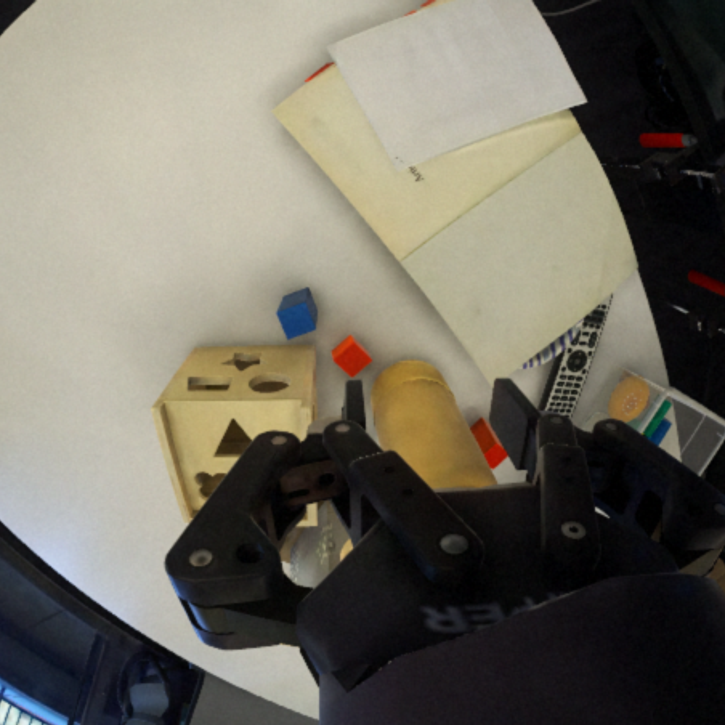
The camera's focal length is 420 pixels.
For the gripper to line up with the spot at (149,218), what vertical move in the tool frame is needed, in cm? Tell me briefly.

Around 8.0 cm up, I think.

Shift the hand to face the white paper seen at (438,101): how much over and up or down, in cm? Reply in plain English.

Needs 4.9 cm to the right and 17.9 cm up to point at the white paper seen at (438,101).

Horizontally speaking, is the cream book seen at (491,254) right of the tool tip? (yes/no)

yes

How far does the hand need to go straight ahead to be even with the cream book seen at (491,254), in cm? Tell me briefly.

About 24.2 cm along the axis.

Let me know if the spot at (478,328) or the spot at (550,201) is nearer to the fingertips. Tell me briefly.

The spot at (478,328).

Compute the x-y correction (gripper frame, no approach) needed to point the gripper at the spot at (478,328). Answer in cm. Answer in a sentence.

The alignment correction needed for the spot at (478,328) in the end effector's frame is 10.0 cm to the right and 4.2 cm down.

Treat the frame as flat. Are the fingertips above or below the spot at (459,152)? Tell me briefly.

In the frame, the fingertips are below the spot at (459,152).

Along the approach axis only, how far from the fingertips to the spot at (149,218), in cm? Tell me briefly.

About 26.9 cm along the axis.

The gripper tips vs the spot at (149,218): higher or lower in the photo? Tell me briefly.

In the photo, the gripper tips appear lower than the spot at (149,218).

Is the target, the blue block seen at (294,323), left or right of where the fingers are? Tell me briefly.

Looks like left.

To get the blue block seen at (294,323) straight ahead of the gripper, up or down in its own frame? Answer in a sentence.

For pointing at the blue block seen at (294,323), the required vertical shift in the end effector's frame is down.

